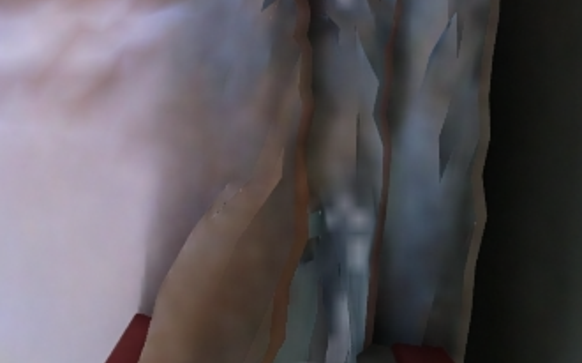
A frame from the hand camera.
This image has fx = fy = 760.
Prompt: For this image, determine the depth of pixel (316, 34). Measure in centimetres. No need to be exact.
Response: 6

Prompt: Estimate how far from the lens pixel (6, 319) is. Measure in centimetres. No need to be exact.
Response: 9

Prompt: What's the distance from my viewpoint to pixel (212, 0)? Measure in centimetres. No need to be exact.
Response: 6

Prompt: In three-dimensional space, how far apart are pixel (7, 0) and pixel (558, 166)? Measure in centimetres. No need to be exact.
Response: 6

